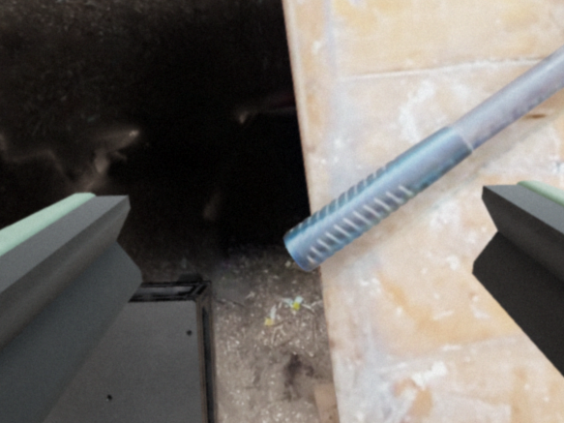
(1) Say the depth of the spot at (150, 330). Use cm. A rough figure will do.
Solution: Approx. 73 centimeters
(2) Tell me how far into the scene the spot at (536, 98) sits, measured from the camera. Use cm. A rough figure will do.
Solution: Approx. 23 centimeters
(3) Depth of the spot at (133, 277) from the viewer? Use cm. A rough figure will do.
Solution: Approx. 9 centimeters
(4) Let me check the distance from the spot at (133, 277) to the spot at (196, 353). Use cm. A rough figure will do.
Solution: Approx. 70 centimeters
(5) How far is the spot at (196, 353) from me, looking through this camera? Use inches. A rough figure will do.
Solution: Approx. 29 inches
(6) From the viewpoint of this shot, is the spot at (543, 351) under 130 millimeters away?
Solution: Yes
